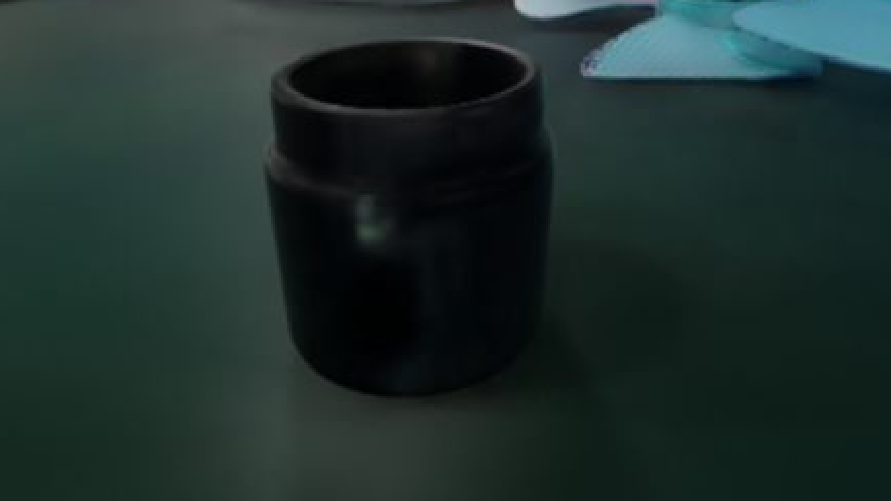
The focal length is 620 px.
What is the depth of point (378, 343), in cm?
7.1
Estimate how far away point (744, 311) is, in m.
0.09
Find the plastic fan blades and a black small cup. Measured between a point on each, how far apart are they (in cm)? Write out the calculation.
Plastic fan blades: pixel (680, 48), depth ≈ 21.4 cm
Black small cup: pixel (421, 282), depth ≈ 6.8 cm
Gap in the image plane ≈ 9.6 cm
Depth gap = 21.4 − 6.8 = 14.6 cm
Straight-line distance = √(gap in the image plane² + depth gap²) = √(9.6² + 14.6²) = 17.5 cm
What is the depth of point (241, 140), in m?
0.15
